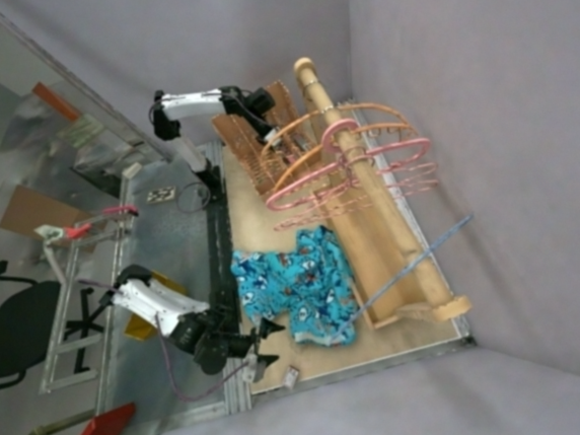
<question>At what distance from the camera does the pink hanger at (x=276, y=196) appear? Tell me briefly.</question>
<answer>I'd say 54.5 cm.</answer>
<question>Can you see whether the spot at (x=90, y=241) or the blue patterned garment at (x=268, y=280) is farther from the camera? Tell me briefly.</question>
<answer>The more distant is the spot at (x=90, y=241).</answer>
<question>What is the direct line distance between the spot at (x=397, y=50) and the pink hanger at (x=276, y=196)? Tell me briefly.</question>
<answer>Straight line: 52.4 cm.</answer>
<question>Note to self: check how much farther the spot at (x=201, y=261) is from the camera than the spot at (x=397, y=50). Tell me briefly.</question>
<answer>Roughly 45.4 cm.</answer>
<question>If I'm looking through this camera, how far away is the spot at (x=211, y=417)? Tell me briefly.</question>
<answer>I'd estimate 81.9 cm.</answer>
<question>depth of the spot at (x=324, y=332)
Tell me briefly.</question>
<answer>Roughly 77.1 cm from the viewpoint.</answer>
<question>Estimate depth: the spot at (x=448, y=396). Tell me briefly.</question>
<answer>Roughly 43.4 cm.</answer>
